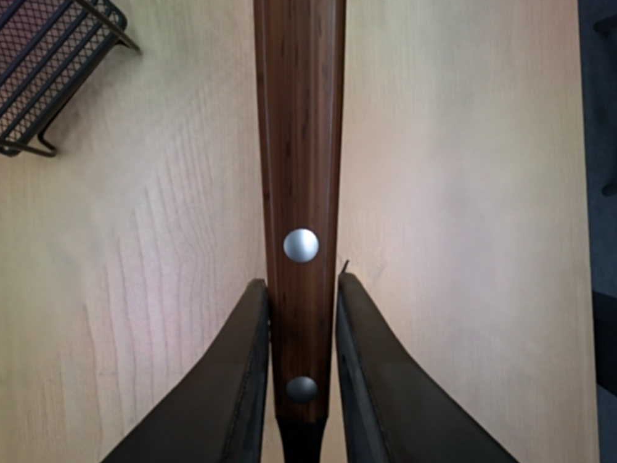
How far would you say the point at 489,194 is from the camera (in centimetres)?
20.2

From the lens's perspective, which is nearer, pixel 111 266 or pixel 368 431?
pixel 368 431

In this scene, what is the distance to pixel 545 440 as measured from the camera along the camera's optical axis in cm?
20.4

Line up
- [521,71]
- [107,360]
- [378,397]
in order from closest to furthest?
[378,397]
[521,71]
[107,360]

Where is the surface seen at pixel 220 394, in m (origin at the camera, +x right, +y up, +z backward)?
(-0.013, -0.024, -0.064)

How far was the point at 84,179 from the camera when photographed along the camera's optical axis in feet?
0.715

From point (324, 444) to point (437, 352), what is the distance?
0.071m

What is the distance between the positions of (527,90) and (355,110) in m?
0.077

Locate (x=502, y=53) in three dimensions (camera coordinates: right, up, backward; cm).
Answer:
(8.7, 8.0, -19.9)

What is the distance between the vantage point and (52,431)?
0.737ft

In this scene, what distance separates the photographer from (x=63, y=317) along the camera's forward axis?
22.2 centimetres

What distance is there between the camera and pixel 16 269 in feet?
0.731

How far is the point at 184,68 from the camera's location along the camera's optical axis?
212 millimetres

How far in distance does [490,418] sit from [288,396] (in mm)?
146

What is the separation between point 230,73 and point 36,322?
0.160 meters

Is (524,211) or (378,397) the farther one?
(524,211)

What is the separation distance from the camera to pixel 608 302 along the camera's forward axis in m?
0.369
